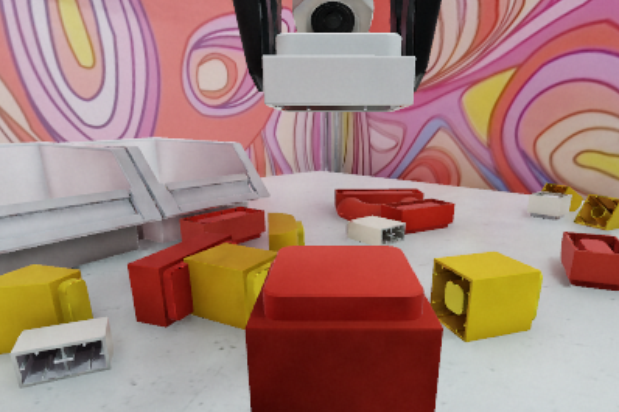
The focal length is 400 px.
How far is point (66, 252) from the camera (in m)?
0.276
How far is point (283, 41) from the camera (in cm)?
8.5
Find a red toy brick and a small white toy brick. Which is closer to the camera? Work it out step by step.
Red toy brick: at (151, 293), depth ≈ 19.8 cm
Small white toy brick: at (67, 341), depth ≈ 16.0 cm
Depths: 16.0 < 19.8
Closer to the camera: small white toy brick
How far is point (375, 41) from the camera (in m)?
0.084
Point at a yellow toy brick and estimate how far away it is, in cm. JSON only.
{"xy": [490, 303], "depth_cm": 18.6}
